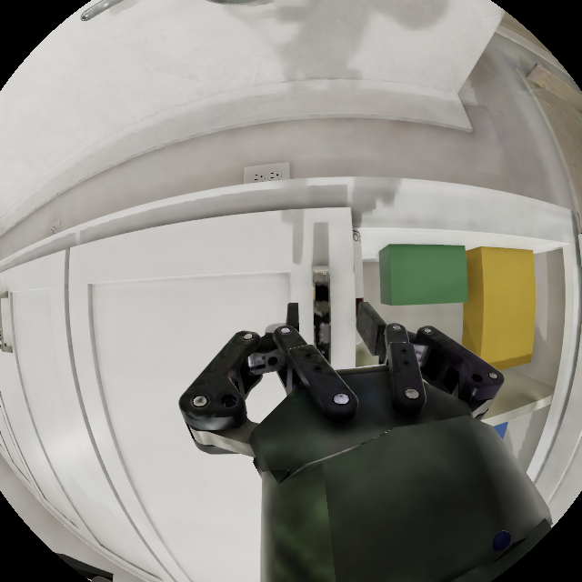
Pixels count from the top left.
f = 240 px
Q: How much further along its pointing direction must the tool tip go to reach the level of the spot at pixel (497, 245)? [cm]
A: About 10.6 cm.
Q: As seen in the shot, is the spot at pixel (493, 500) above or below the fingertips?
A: Below.
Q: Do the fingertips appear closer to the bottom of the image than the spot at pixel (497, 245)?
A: Yes.
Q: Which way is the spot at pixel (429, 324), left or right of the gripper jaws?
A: Right.
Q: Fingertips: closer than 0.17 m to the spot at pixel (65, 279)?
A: No.
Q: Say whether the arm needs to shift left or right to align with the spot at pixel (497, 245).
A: Right.
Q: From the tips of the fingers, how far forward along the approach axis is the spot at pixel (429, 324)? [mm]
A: About 257 mm.
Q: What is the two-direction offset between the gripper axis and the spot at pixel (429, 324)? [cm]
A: 29.0 cm to the right; 16.6 cm down.
